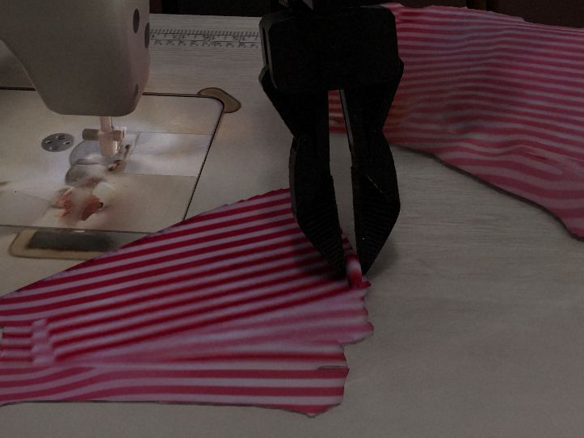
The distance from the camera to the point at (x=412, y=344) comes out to 930 mm.
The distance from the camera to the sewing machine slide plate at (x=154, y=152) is 1117 mm.
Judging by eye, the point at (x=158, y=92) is 1185 mm from the camera.
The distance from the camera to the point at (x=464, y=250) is 1004 mm.
